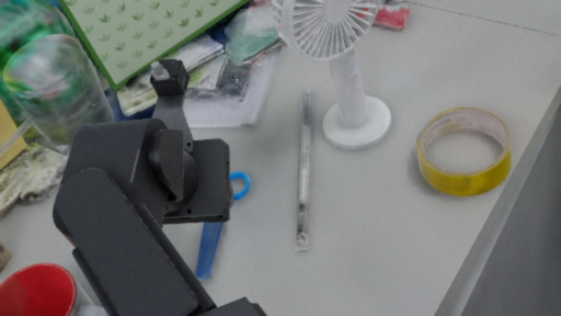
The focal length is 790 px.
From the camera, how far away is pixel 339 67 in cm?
76.6

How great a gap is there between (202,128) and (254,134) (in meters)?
0.065

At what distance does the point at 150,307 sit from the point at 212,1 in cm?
55.6

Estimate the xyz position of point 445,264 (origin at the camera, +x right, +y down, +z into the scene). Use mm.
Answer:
(146, 95, 703)

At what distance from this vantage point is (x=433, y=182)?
754 mm

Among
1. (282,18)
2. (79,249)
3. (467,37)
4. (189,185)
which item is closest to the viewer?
(79,249)

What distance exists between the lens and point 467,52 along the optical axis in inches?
34.30

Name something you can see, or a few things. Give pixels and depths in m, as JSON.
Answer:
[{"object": "long thin wrapped straw", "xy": [306, 161], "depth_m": 0.815}, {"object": "red packet", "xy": [393, 20], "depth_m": 0.917}, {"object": "clear jar", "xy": [77, 98], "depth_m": 0.853}, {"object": "blue scissors", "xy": [208, 246], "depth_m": 0.770}, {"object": "white desk fan", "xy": [327, 34], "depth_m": 0.728}, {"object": "yellow tape roll", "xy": [462, 116], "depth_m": 0.784}]

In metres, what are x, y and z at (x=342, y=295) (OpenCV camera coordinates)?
(0.055, 0.122, 0.707)

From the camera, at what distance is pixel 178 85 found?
0.686m

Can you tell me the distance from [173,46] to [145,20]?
4.6 cm

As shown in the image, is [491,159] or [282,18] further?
[491,159]

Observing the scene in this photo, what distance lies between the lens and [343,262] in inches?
28.73

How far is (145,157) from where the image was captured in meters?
0.571

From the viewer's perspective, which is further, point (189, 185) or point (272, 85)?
point (272, 85)

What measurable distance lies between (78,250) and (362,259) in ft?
0.963

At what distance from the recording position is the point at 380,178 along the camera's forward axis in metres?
0.784

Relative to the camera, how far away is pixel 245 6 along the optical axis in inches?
38.57
